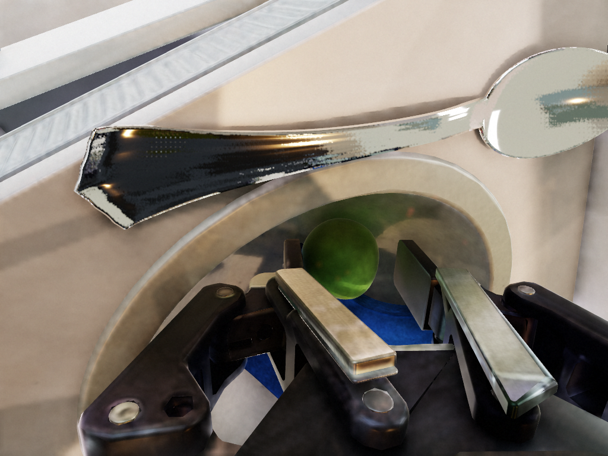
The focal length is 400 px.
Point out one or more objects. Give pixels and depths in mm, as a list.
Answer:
- silver spoon [540,104]: 122 mm

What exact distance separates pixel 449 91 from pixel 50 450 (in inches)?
5.76

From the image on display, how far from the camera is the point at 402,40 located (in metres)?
0.10

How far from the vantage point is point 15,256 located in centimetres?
8.1

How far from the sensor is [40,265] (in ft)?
0.28

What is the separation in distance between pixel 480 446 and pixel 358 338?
0.03 m

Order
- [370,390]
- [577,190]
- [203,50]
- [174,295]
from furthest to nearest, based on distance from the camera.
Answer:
[577,190]
[203,50]
[174,295]
[370,390]

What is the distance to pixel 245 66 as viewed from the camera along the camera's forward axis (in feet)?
0.28

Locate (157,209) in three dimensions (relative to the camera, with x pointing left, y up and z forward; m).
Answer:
(0.032, 0.004, 0.087)

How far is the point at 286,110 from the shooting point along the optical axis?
91 mm

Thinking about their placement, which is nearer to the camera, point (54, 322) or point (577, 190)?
point (54, 322)

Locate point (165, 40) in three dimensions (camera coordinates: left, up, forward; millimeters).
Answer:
(54, 73, 156)

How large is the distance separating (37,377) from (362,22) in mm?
113

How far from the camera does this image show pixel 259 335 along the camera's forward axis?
12.2cm

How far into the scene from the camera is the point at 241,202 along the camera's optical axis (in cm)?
9.6

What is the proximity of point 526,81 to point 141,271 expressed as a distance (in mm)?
117

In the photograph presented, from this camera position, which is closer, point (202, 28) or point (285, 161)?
point (285, 161)

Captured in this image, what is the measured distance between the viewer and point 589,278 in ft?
0.62
